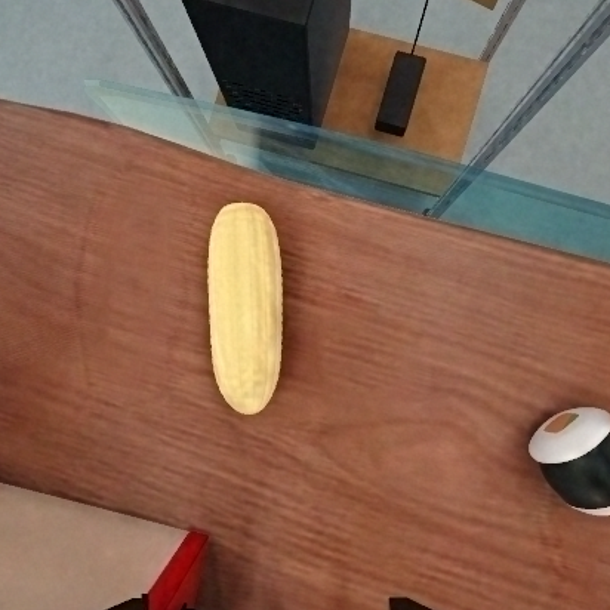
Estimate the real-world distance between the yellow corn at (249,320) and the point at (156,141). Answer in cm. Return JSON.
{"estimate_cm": 11.2}
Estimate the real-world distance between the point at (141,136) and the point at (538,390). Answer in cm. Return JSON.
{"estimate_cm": 23.3}
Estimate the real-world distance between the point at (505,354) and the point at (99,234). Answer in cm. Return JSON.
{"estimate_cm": 20.9}
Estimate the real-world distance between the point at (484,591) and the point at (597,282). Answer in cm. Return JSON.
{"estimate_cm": 15.7}
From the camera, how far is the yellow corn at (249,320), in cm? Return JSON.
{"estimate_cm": 15.6}
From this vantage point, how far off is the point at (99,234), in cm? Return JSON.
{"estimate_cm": 19.6}
